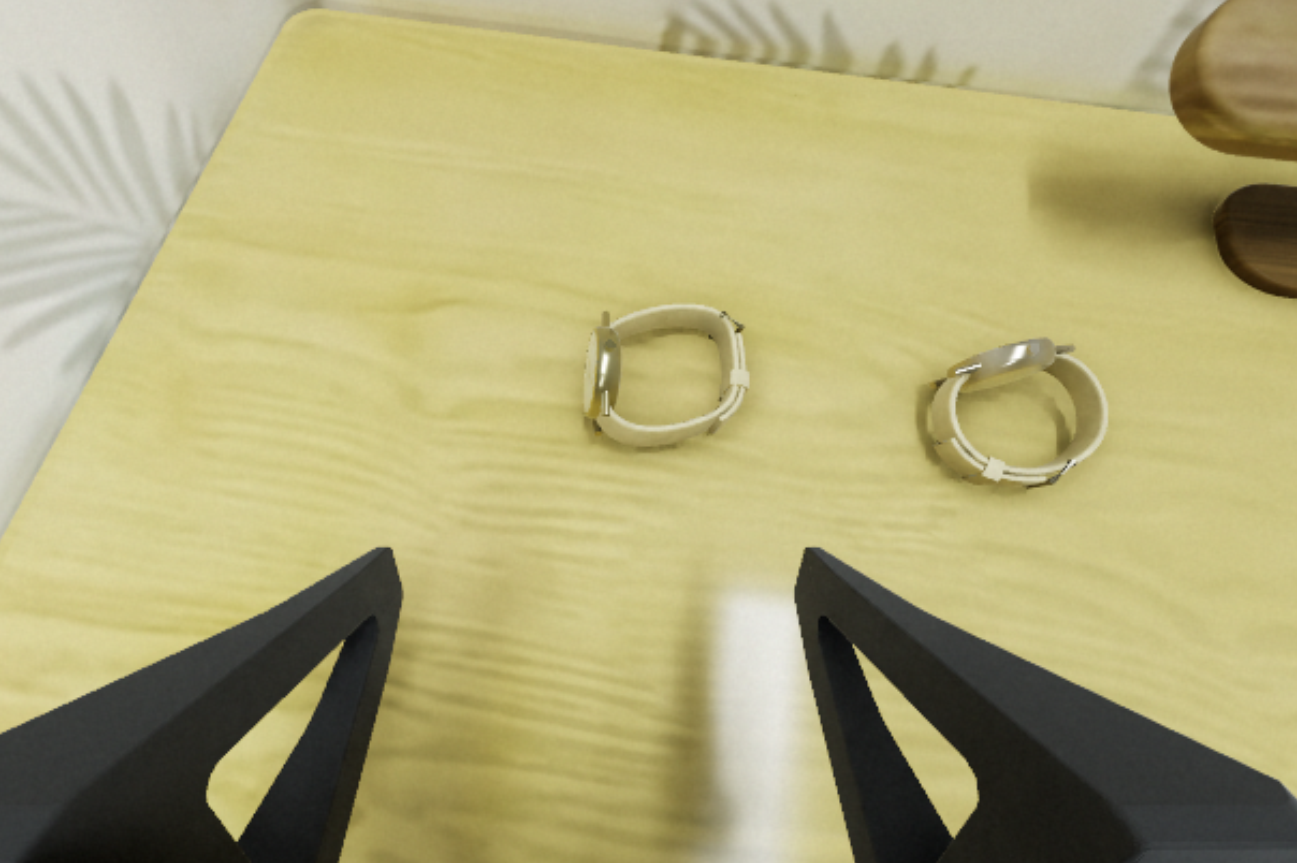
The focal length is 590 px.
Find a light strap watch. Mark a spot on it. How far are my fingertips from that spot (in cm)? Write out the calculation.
Where the fingertips would meet: at (598, 570), depth ~ 12.9 cm
Light strap watch: at (969, 374), depth ~ 20.1 cm
Forward = object depth - fingertip depth = 20.1 - 12.9 = 7.2 cm
Right of the fingertips ~ 12.5 cm
Down from the fingertips ~ -5.8 cm
Total distance = sqrt(forward**2 + right**2 + down**2) = sqrt(7.2**2 + 12.5**2 + (-5.8)**2) = 15.5 cm
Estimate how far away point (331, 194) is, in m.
0.261
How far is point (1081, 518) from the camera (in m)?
0.205
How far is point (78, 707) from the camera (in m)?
0.067
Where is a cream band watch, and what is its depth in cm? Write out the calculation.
Position in the image: (610, 363)
Opposite edges: (584, 375), (749, 375)
Apparent size = 749 - 584 = 165 px
Actual size ~ 5.9 cm
Depth = focal length * actual size / apparent size = 590 * 5.9 / 165 = 21.1 cm
